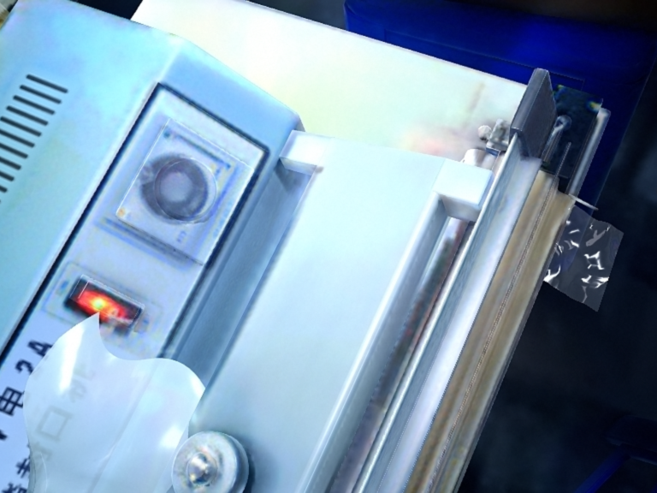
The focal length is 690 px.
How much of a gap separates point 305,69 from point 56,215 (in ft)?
0.632

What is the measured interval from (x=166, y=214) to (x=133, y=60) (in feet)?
0.256

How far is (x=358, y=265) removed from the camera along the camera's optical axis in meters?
0.299

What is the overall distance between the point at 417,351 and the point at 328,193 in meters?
0.085

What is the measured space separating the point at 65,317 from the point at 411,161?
16.9 cm

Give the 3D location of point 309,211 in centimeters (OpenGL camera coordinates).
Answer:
(-0.9, 1.6, -32.4)

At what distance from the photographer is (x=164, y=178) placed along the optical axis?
315 mm

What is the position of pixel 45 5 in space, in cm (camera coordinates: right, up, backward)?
(-14.5, 12.4, -35.1)

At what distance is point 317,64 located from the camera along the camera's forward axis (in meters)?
0.436

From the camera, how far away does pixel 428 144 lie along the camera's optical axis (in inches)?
15.98

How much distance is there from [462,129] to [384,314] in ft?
0.538

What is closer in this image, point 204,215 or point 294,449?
point 294,449

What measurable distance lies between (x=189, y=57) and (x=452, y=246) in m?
0.164

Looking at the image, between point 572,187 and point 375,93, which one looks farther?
point 375,93

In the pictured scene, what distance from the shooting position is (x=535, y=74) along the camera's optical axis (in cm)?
29.9

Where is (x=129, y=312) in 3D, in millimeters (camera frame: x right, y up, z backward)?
(-89, -30, -308)

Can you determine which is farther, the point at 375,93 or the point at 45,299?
the point at 375,93

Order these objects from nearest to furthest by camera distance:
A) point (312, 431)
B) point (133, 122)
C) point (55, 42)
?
point (312, 431), point (133, 122), point (55, 42)

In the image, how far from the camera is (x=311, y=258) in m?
0.312

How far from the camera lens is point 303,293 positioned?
30.6cm

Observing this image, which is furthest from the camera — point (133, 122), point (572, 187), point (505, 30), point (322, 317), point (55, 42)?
point (505, 30)

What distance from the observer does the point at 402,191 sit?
30.5 cm

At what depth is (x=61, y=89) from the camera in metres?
0.333
